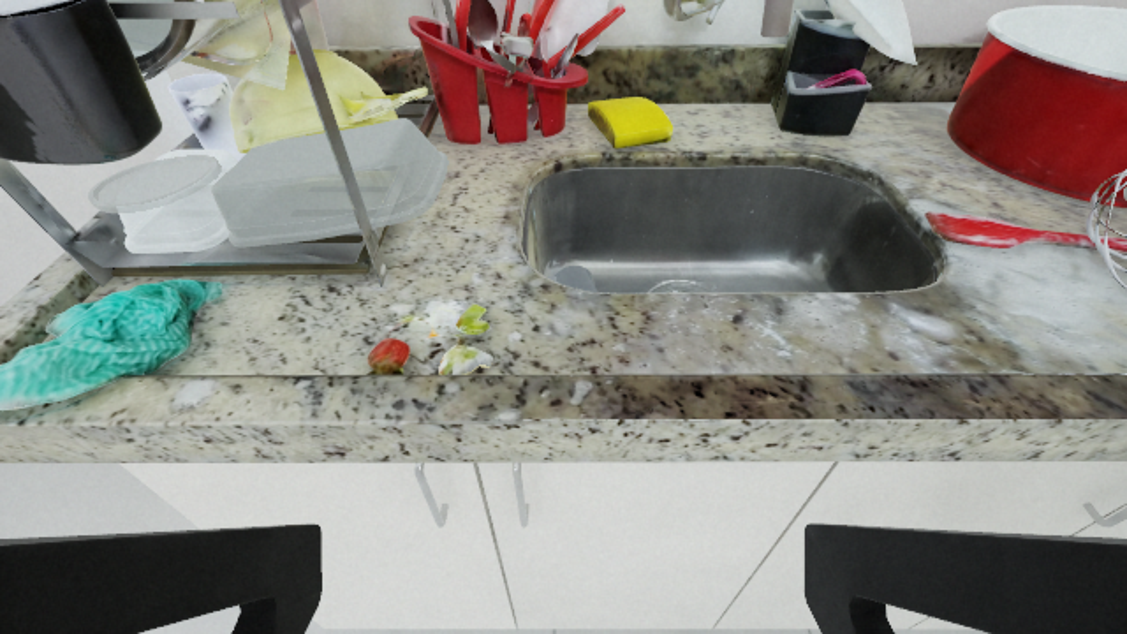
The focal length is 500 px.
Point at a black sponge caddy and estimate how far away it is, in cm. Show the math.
Pixel: (817, 41)
Endpoints: (782, 64), (871, 88)
Span in the image = sqrt((871 - 782)**2 + (88 - 64)**2) = 92 px
Real span ~ 12.5 cm
Distance = focal length * real span / span in the image = 500 * 12.5 / 92 = 67.9 cm
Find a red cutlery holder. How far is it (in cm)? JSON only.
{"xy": [460, 124], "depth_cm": 65.1}
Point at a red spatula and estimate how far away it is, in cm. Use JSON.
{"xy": [979, 228], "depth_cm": 51.3}
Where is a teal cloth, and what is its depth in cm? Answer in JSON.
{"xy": [83, 339], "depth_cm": 35.9}
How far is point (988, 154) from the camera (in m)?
0.607
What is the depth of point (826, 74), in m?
0.677
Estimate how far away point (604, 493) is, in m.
0.535
